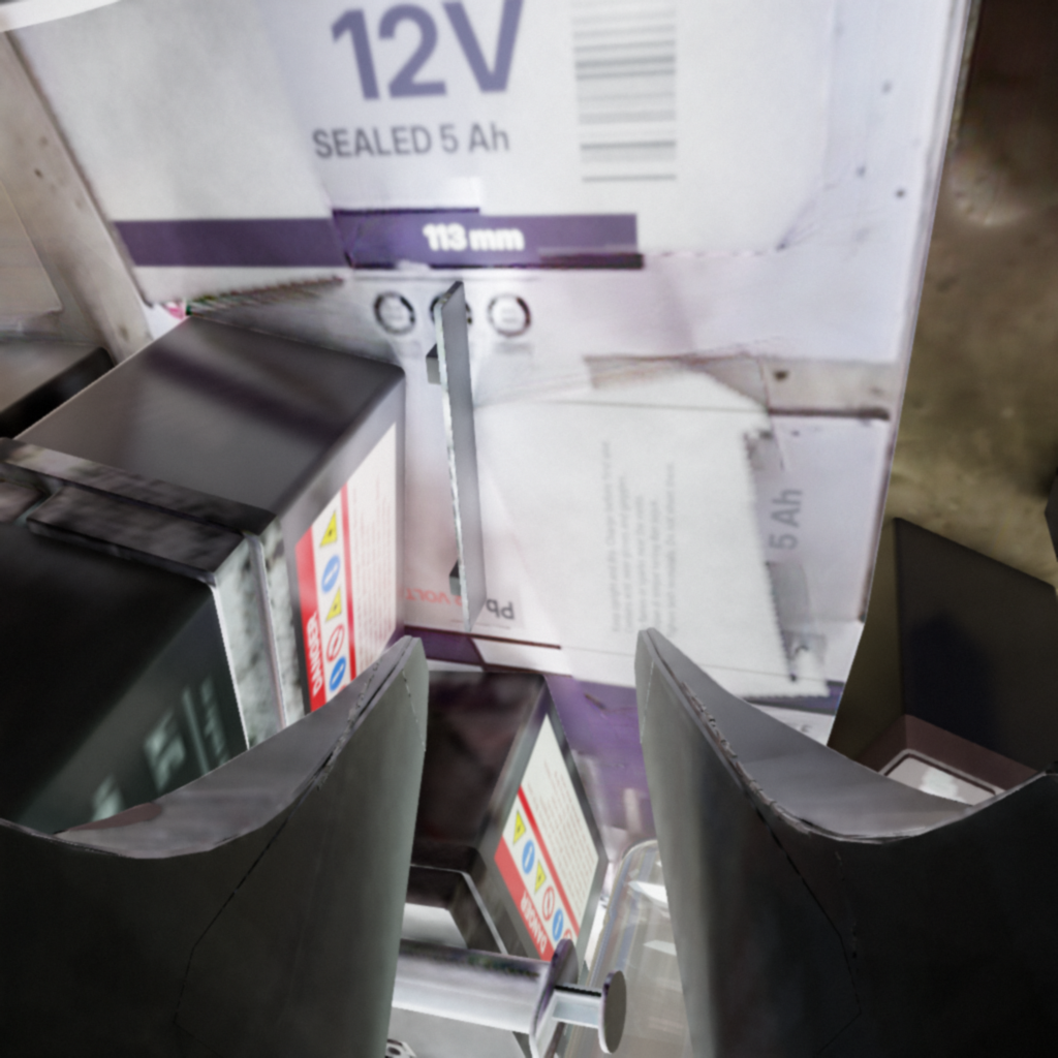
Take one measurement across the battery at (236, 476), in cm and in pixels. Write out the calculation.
Real size ≈ 12.1 cm
Endpoints: (116, 366), (403, 630)
Apparent size = sqrt((403 - 116)^2 + (630 - 366)^2) = 390 px
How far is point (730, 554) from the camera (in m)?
0.247
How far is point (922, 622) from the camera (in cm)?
54.3
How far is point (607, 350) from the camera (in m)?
0.219
